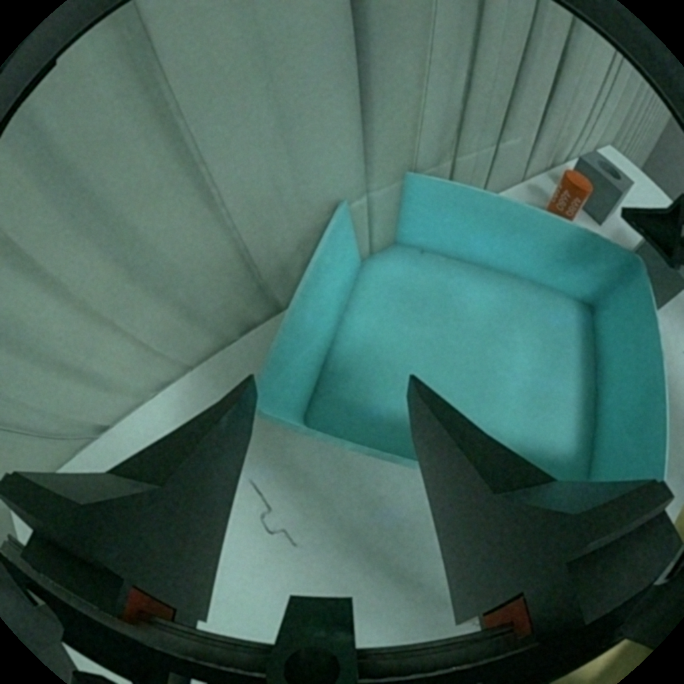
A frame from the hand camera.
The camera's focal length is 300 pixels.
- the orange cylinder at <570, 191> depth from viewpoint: 284 mm.
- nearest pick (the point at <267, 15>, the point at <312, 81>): The point at <267, 15>.
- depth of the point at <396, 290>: 310 mm.
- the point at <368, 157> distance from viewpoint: 218 mm.
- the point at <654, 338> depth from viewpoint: 171 mm.
